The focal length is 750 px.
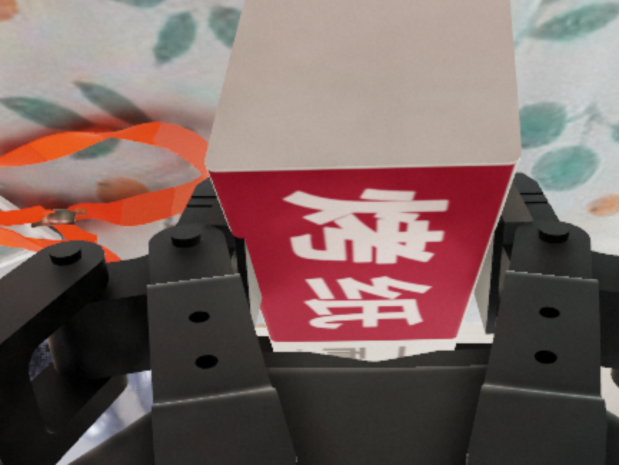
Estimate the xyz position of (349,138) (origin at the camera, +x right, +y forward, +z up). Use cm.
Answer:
(0.6, 10.5, 1.3)

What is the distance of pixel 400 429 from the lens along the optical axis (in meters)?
0.076

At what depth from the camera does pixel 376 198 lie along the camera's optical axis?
4.34 inches

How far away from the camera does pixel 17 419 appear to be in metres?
0.095

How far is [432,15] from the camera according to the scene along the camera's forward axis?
11.7cm

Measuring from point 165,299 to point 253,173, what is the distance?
0.025 metres

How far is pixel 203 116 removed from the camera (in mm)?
299

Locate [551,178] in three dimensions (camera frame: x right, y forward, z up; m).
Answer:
(0.113, 0.336, 0.025)

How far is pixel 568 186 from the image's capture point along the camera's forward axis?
34.3cm

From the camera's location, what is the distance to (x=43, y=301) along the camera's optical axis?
0.100 metres

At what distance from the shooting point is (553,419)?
64mm

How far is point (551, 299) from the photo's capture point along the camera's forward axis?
3.40 inches

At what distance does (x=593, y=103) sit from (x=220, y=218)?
0.217 meters

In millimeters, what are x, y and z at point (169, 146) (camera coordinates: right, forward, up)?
(-56, 293, 34)

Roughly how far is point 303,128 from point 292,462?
2.26 inches
